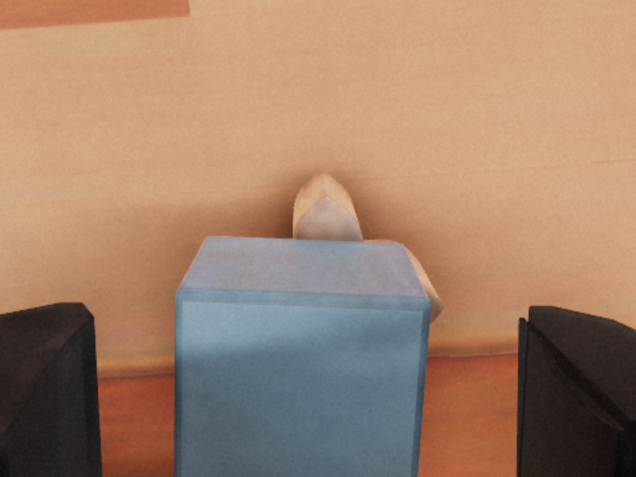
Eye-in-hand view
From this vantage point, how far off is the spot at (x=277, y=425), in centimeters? about 10.1 cm
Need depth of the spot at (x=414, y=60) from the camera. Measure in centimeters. about 14.6 cm
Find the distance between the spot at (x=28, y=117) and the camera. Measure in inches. about 5.8 in
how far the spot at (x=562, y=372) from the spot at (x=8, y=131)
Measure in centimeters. about 10.0 cm
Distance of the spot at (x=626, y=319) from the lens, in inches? about 6.2 in
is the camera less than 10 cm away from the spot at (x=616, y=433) yep
